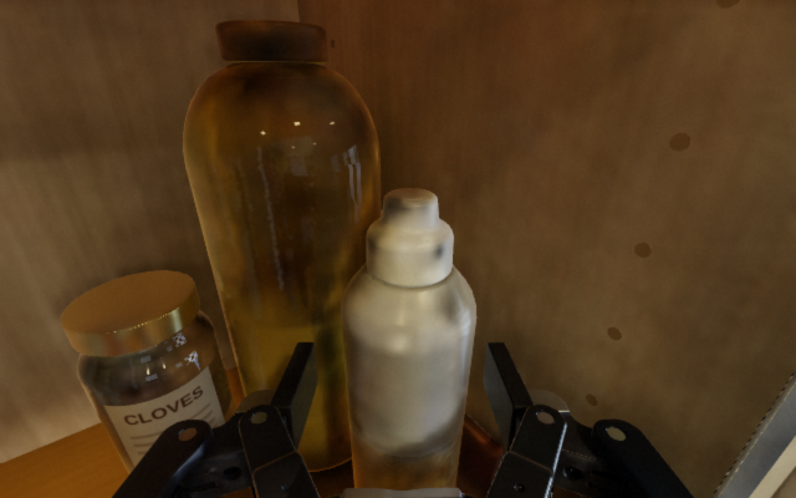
wrist camera: gripper needs up or down to point at the spot at pixel (47,40)?
A) down B) up
B)
How far left/right must the TCP travel to sit in line with the spot at pixel (464,260)?
A) right 1.2in B) left 1.2in
A)
Relative to the hand, does the spot at pixel (374,197) fall on the left or right?
A) right B) left
B)
Suppose you drive the end effector forward by 3.6in. Would you still come up short of the spot at pixel (47,40)?
A) Yes B) No
B)
How far forward, along the gripper's axis, is the spot at pixel (374,197) from the tips of the jaws?
A) 1.0in B) 5.2in C) 3.0in D) 1.7in
D)
